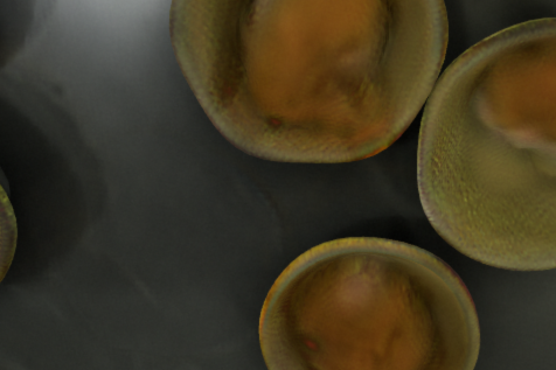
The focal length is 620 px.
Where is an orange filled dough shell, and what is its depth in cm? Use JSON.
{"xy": [362, 348], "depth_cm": 14.7}
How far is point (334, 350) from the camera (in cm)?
14.7
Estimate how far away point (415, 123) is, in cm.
14.7
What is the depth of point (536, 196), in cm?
14.8
